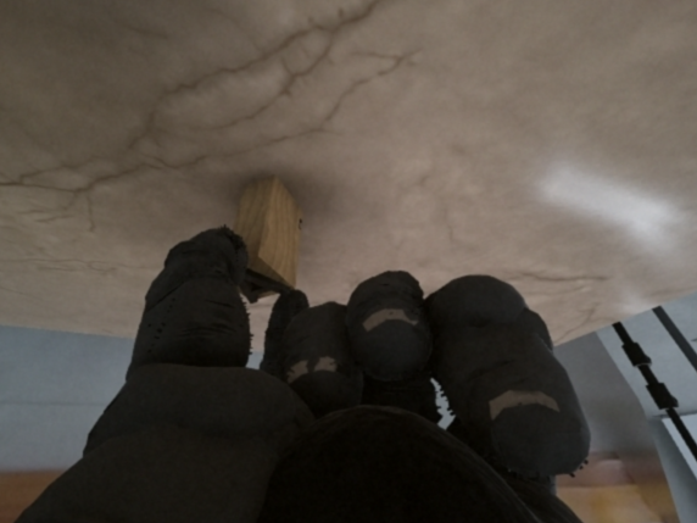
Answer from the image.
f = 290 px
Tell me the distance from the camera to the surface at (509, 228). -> 17.7 cm
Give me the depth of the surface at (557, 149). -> 13.5 cm
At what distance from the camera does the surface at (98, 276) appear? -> 20.3 cm
